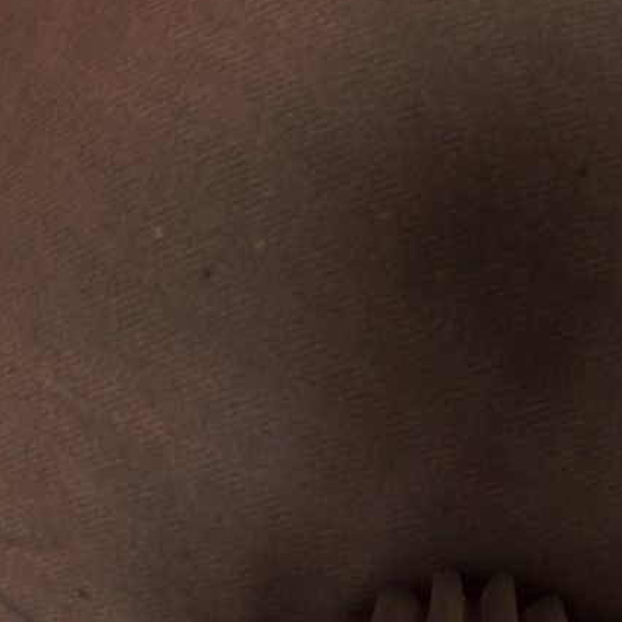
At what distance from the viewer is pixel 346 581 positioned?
0.089 metres

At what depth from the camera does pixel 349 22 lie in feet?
0.280

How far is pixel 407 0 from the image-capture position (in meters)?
0.083

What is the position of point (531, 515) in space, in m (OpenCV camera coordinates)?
(0.030, 0.028, 0.082)

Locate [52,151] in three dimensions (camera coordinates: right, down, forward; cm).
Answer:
(-4.2, -2.5, 9.8)

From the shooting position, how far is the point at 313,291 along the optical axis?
0.289 ft

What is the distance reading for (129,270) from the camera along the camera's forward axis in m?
0.095

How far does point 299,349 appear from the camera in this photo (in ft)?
0.292

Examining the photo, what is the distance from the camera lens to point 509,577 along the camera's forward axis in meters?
0.082

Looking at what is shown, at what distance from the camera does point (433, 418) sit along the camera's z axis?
0.085m

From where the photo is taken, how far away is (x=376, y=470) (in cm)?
8.7
